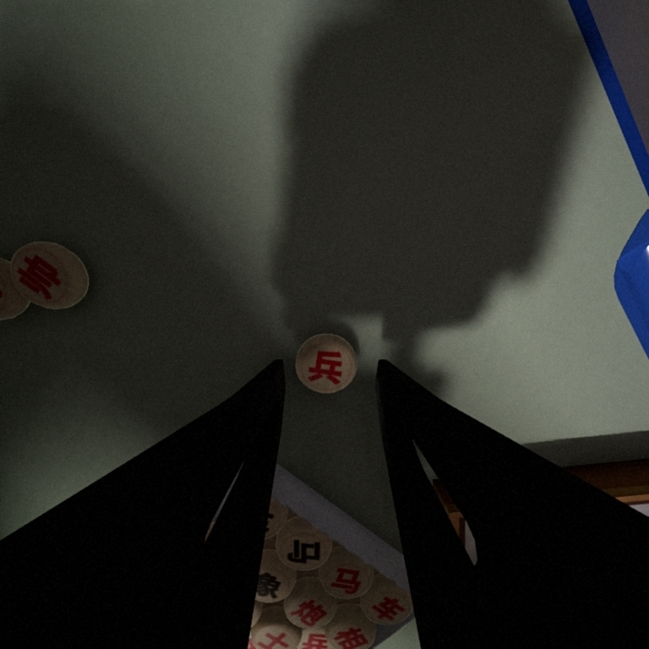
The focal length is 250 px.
Query: Is the surface at x=306, y=623 less than 8.1 cm from the camera?
Result: No.
Query: Taking the surface at x=27, y=288 as the reference, how far behind it is the white tray box at x=368, y=553 in depth? (Unit: centimeters) Just the number.
Result: 2.2
Query: What's the camera depth reading for the surface at x=344, y=564? (Unit: centimeters) Just the number.
Result: 11.7
Query: what depth is the surface at x=209, y=548 at
(Unit: centimeters) Just the number.
Result: 6.3
Query: Report the depth value at the surface at x=84, y=597. (Unit: centimeters) Just the number.
Result: 2.2
Query: does the surface at x=253, y=482 exceed 6 cm in distance from the camera
Result: Yes.
